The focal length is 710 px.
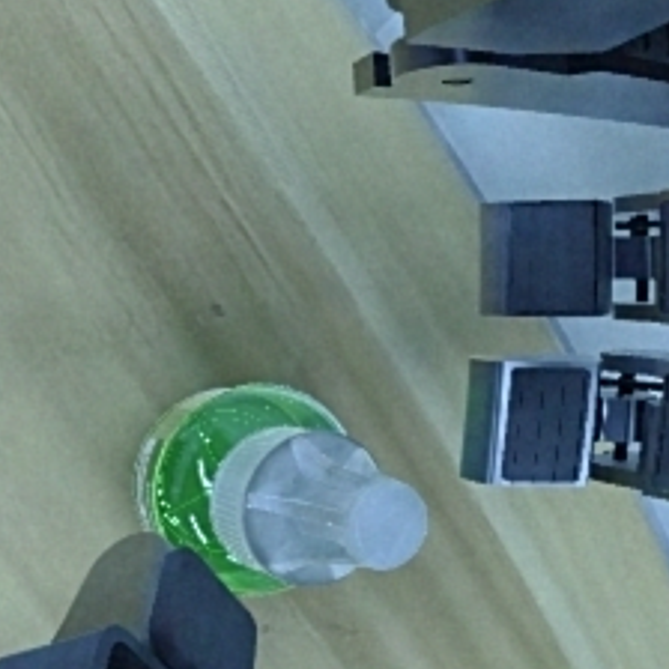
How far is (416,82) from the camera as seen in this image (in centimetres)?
6.2

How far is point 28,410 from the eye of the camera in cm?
15.0

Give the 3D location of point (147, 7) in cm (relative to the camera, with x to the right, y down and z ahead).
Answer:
(-4.9, -8.9, 17.3)

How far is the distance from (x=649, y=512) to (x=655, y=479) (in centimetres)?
14.5

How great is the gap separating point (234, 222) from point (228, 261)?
1.0cm

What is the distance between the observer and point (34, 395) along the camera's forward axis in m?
0.151

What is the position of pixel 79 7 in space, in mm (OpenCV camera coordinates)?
(-66, -86, 164)

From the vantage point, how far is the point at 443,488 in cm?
19.8

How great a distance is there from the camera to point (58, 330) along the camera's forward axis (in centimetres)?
15.5

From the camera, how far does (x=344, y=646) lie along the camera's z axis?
0.180 meters

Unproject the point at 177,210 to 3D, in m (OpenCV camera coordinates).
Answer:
(-0.039, -0.031, 0.171)

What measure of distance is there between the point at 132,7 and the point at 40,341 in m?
0.094

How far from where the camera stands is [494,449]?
0.127 metres

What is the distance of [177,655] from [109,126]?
0.132 m

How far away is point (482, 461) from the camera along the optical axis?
0.128 m

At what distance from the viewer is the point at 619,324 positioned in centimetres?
20.6

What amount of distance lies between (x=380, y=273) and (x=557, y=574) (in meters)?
0.114
